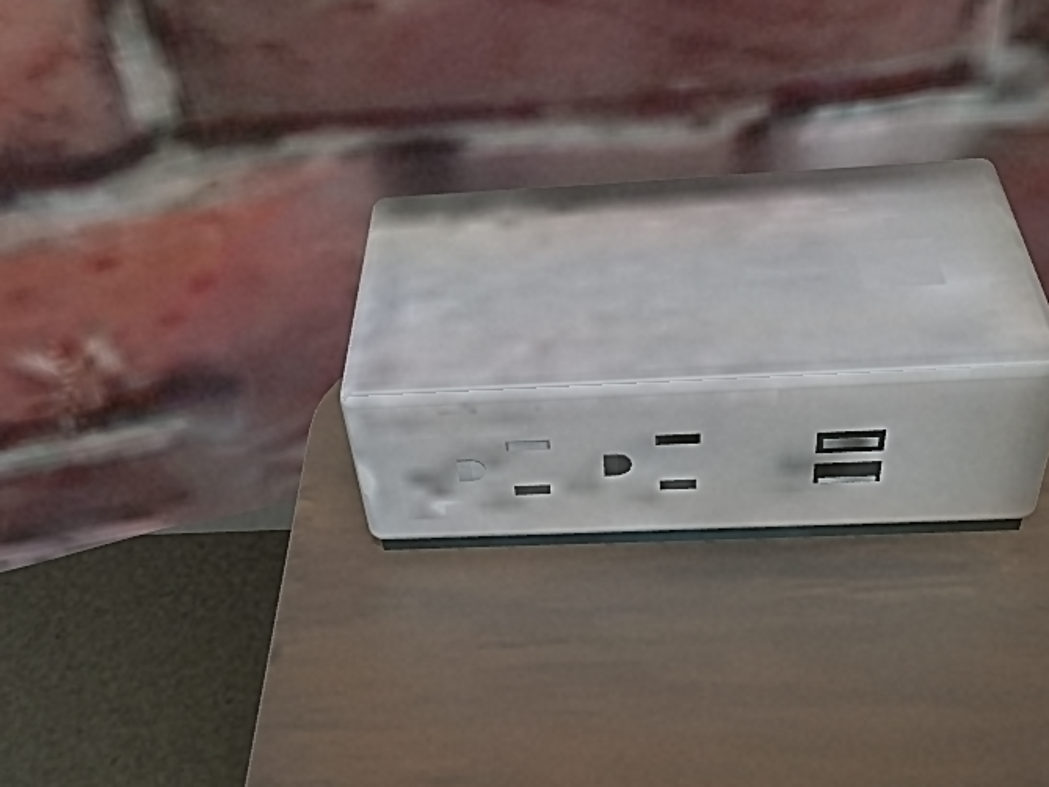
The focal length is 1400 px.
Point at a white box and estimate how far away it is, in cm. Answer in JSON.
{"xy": [549, 377], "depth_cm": 27.4}
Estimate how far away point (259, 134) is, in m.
0.322
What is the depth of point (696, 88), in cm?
30.9
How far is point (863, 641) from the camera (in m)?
0.279
